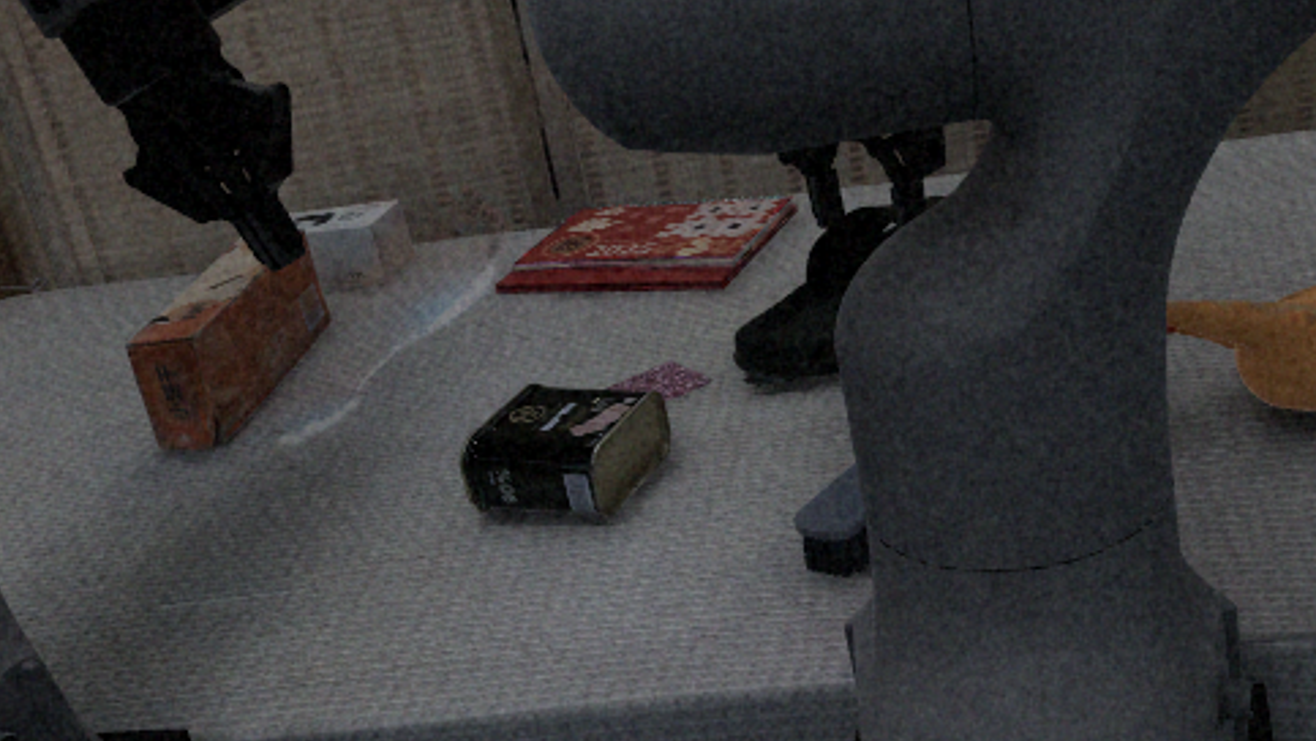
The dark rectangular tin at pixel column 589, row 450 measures 0.126 meters across.
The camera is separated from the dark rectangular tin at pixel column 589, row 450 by 0.903 meters.
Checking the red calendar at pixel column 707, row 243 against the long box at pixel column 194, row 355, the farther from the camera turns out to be the red calendar.
